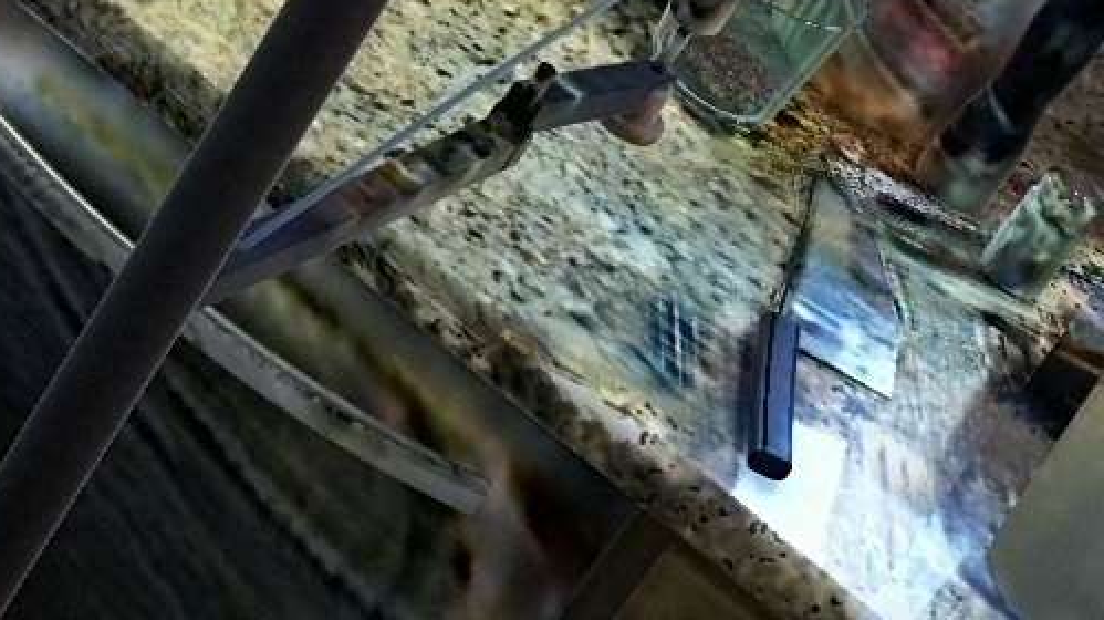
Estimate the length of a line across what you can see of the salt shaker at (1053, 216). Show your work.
True size: about 8.6 cm
Edges: (1001, 285), (1084, 177)
Apparent size = sqrt((1084 - 1001)^2 + (285 - 177)^2) = 136 px
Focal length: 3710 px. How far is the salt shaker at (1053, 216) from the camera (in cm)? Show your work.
Depth = focal length * true size / apparent size = 3710 * 8.6 / 136 = 234.6 cm
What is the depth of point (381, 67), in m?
2.205
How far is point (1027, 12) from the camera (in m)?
2.390
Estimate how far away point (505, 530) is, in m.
2.113
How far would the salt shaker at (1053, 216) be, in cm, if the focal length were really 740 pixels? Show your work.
Depth = focal length * true size / apparent size = 740 * 8.6 / 136 = 46.8 cm
